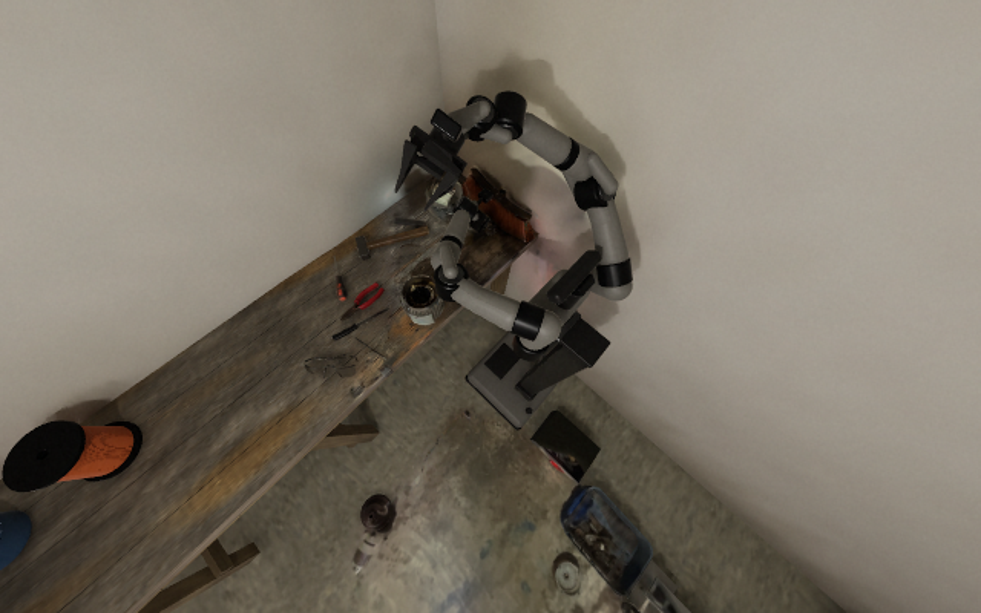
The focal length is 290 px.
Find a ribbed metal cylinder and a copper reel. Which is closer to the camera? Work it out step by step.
Ribbed metal cylinder: pixel (428, 285), depth: about 102.5 cm
Copper reel: pixel (108, 445), depth: about 80.2 cm
Comparison: 80.2 < 102.5
Closer: copper reel
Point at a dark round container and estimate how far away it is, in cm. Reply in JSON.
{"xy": [376, 518], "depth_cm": 163.7}
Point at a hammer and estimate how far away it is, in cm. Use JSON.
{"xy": [364, 245], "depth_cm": 115.0}
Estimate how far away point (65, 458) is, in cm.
72.3
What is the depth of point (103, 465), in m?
0.799
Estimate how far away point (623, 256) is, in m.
0.741
